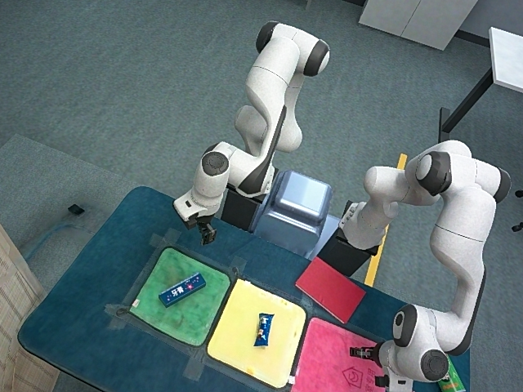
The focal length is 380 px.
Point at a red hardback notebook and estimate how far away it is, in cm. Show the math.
Position in the image: (327, 279)
Edge pixels: (305, 270), (355, 308)
Apparent size = sqrt((355 - 305)^2 + (308 - 270)^2) = 63 px
True size: about 21.9 cm
Depth = focal length * true size / apparent size = 380 * 21.9 / 63 = 132.1 cm
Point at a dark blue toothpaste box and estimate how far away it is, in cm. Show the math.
Position in the image: (181, 287)
Edge pixels: (161, 302), (203, 277)
Apparent size = sqrt((203 - 161)^2 + (302 - 277)^2) = 49 px
True size: about 16.6 cm
Depth = focal length * true size / apparent size = 380 * 16.6 / 49 = 128.7 cm
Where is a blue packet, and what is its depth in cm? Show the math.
Position in the image: (261, 325)
Edge pixels: (261, 346), (266, 313)
Apparent size = sqrt((266 - 261)^2 + (346 - 313)^2) = 33 px
True size: about 10.7 cm
Depth = focal length * true size / apparent size = 380 * 10.7 / 33 = 123.2 cm
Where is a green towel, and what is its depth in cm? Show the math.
Position in the image: (176, 270)
Edge pixels: (134, 283), (204, 323)
Apparent size = sqrt((204 - 134)^2 + (323 - 283)^2) = 81 px
True size: about 28.2 cm
Depth = focal length * true size / apparent size = 380 * 28.2 / 81 = 132.3 cm
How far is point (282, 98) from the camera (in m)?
1.019
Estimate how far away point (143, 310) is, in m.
1.293
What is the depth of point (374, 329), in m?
1.366
